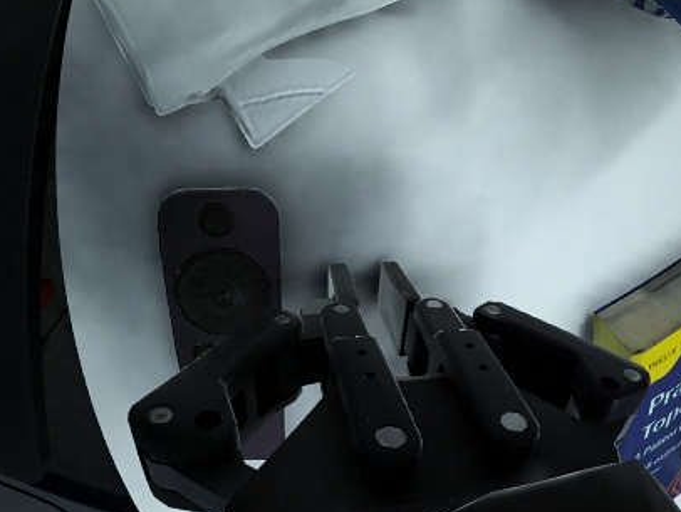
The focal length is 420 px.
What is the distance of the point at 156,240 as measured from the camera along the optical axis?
155mm

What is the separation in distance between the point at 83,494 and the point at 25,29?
1.67m

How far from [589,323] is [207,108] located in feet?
0.72

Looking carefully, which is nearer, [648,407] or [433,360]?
[433,360]

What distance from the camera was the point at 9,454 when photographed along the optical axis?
182mm

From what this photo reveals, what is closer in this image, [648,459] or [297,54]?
[297,54]

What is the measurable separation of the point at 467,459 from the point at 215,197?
4.59 inches

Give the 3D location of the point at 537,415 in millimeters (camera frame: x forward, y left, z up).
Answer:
(84, -45, -36)

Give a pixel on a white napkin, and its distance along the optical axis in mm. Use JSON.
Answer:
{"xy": [192, 9], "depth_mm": 118}

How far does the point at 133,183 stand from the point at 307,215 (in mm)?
69

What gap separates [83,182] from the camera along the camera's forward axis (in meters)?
0.14

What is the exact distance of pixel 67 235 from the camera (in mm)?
148

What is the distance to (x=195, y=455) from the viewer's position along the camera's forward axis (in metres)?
0.07

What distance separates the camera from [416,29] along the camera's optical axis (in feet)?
0.46

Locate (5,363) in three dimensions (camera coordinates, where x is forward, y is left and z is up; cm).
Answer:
(16.0, 16.9, -5.7)

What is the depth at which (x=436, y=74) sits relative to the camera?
0.15 meters

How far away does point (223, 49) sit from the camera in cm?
12.2

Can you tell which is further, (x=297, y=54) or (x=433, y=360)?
(x=297, y=54)
